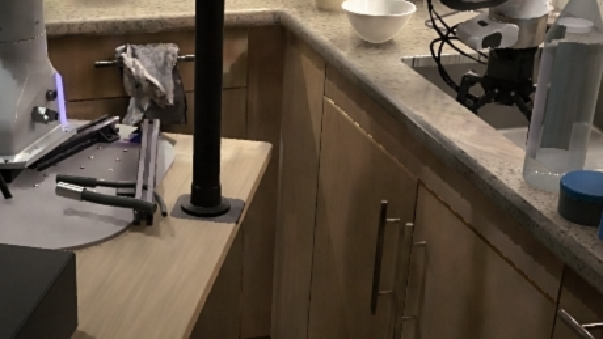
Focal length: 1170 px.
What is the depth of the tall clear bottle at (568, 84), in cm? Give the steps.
Real size: about 7.4 cm
Endpoints: (537, 78), (598, 90)
Apparent size = sqrt((598 - 537)^2 + (90 - 78)^2) = 62 px
Distance from the camera = focal length * real size / apparent size = 1170 * 7.4 / 62 = 139.6 cm
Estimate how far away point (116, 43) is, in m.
2.234
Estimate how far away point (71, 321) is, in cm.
120.7
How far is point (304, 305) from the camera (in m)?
2.394
